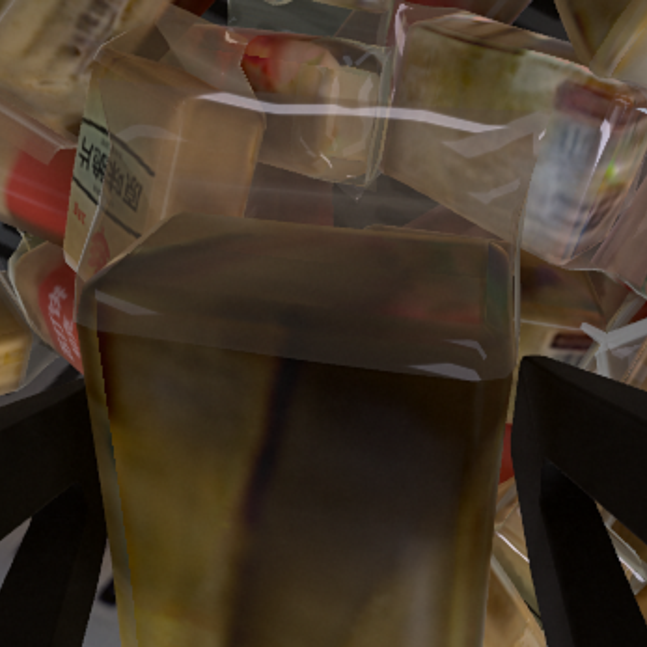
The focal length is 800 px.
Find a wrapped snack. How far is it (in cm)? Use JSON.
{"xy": [269, 314], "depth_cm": 7.5}
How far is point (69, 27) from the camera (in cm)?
21.9
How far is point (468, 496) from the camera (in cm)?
7.8
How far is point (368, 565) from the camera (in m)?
0.084
